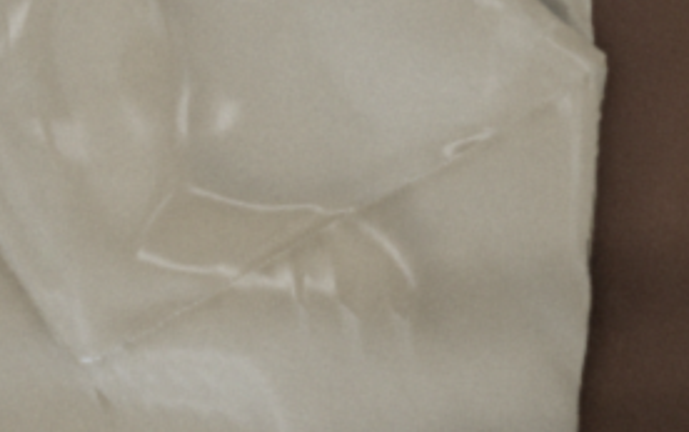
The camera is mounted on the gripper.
Question: From the camera, how far is point (x=153, y=138)? No need to be exact.
Answer: Somewhere near 27 centimeters.

Question: 10 centimeters — is point (x=413, y=166) closer than that to the camera?
Answer: Nope.

Question: Estimate the distance that separates point (x=413, y=166) and point (x=320, y=158). No need to be exact.
Answer: Close to 3 centimeters.

Question: I'd like the distance from the camera to point (x=480, y=123). No need to be exact.
Answer: 26 centimeters, roughly.

Question: Let me check the distance from point (x=131, y=380) to point (x=153, y=138). No need to be exact.
Answer: Close to 9 centimeters.

Question: Compute the depth of point (x=131, y=380) in camera coordinates. No need to be exact.
Answer: Depth: 29 centimeters.

